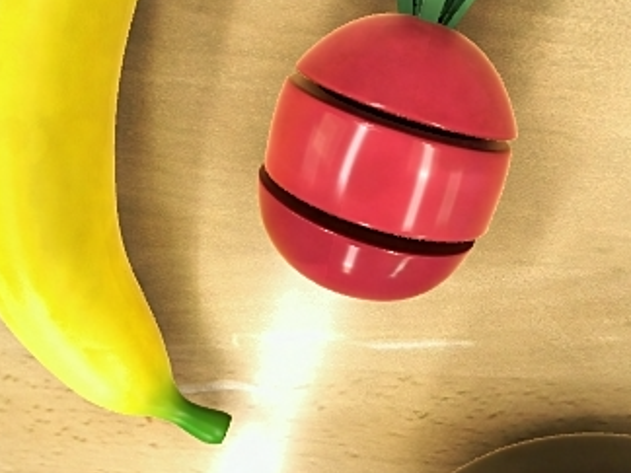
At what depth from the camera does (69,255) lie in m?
0.161

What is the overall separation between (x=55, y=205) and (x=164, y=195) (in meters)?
0.036

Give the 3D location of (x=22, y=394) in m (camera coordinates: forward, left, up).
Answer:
(0.233, 0.101, -0.057)

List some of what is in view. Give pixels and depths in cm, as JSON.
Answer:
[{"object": "red radish", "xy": [384, 49], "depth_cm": 11.6}, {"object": "yellow banana", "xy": [37, 76], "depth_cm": 13.7}]

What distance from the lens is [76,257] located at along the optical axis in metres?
0.162

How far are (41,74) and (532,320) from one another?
136 millimetres

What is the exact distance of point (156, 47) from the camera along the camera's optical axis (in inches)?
6.54

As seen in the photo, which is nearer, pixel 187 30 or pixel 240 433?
pixel 187 30

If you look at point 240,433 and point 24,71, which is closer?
point 24,71

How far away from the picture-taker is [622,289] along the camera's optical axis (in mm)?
168

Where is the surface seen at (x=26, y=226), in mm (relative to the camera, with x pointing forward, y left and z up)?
(152, 63, 1)

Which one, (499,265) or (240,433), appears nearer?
(499,265)

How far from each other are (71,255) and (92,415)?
9.6cm

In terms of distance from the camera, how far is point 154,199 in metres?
0.186

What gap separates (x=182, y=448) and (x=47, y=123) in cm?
13.5

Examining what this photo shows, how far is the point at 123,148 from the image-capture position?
18.1 centimetres

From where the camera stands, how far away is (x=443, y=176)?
114mm

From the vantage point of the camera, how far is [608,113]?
0.148 meters
